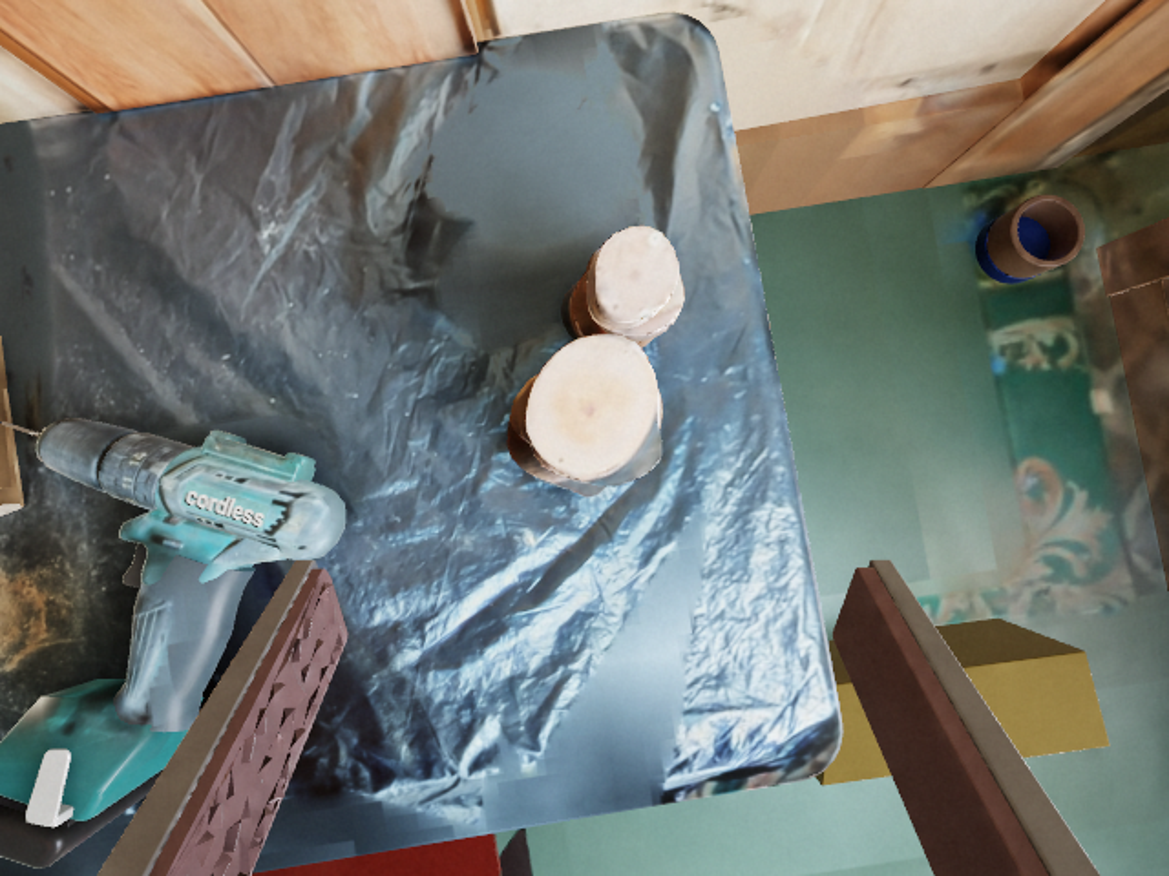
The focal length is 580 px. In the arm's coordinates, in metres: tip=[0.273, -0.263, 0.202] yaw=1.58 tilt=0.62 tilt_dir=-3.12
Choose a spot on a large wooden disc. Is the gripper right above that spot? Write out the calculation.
Large wooden disc: at (616, 415)
Spot straight below the gripper: (590, 500)
Offset right in the picture ≈ 0.016 m
Offset up in the picture ≈ 0.055 m
Picture right, in the arm's axes = (cos(yaw), sin(yaw)) = (cos(1.58), sin(1.58)) = (-0.009, 1.000)
Picture up, in the arm's axes = (-sin(yaw), cos(yaw)) = (-1.000, -0.009)
Move = offset right × picture right + offset up × picture up = 0.016 × (-0.009, 1.000) + 0.055 × (-1.000, -0.009) = (-0.055, 0.016) m
Target = tip + move = (0.273, -0.263) + (-0.055, 0.016) = (0.218, -0.247) m
Distance to move = √((-0.055)² + 0.016²) = 0.057 m
Lined up (within 0.02 m)? 0.057 ≥ 0.02, so no
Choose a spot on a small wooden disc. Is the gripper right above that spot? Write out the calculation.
Small wooden disc: at (618, 274)
Spot straight below the gripper: (590, 500)
Offset right in the picture ≈ 0.015 m
Offset up in the picture ≈ 0.133 m
Picture right, in the arm's axes = (cos(yaw), sin(yaw)) = (cos(1.58), sin(1.58)) = (-0.009, 1.000)
Picture up, in the arm's axes = (-sin(yaw), cos(yaw)) = (-1.000, -0.009)
Move = offset right × picture right + offset up × picture up = 0.015 × (-0.009, 1.000) + 0.133 × (-1.000, -0.009) = (-0.133, 0.014) m
Target = tip + move = (0.273, -0.263) + (-0.133, 0.014) = (0.140, -0.249) m
Distance to move = √((-0.133)² + 0.014²) = 0.134 m
Lined up (within 0.02 m)? 0.134 ≥ 0.02, so no
